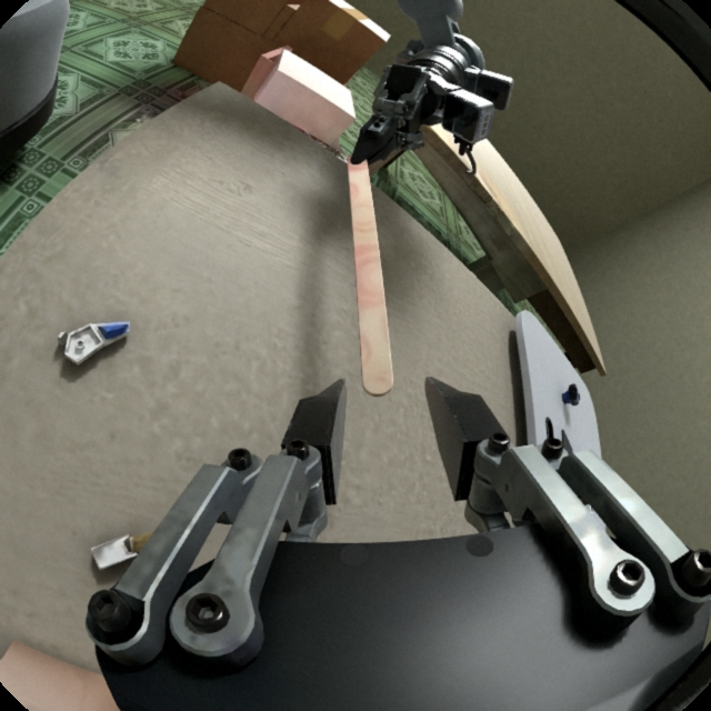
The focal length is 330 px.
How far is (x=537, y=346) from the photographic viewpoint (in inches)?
15.60

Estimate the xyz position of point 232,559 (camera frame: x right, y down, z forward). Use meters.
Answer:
(-0.016, 0.027, 0.037)

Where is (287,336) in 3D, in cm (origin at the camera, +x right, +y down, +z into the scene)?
(-3.8, -1.1, 18.3)

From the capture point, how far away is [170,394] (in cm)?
13.1

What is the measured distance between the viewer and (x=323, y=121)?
45.6 centimetres

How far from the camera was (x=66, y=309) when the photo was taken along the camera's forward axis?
107mm

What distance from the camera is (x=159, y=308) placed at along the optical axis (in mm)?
139

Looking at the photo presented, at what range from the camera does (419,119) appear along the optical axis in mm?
262

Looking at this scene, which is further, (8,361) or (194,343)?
(194,343)

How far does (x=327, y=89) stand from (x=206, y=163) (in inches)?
16.05

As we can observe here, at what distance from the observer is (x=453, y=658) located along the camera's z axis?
27 mm

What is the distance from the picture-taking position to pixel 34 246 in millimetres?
100

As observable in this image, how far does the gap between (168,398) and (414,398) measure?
16.5cm

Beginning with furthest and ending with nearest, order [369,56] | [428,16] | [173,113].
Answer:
[369,56]
[428,16]
[173,113]

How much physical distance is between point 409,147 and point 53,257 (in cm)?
28.2

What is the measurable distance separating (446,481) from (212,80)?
91.6 centimetres

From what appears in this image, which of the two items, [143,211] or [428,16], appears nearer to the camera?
[143,211]

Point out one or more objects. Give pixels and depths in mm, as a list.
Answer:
- flat stick (371, 352): 155 mm
- plain carton (291, 94): 399 mm
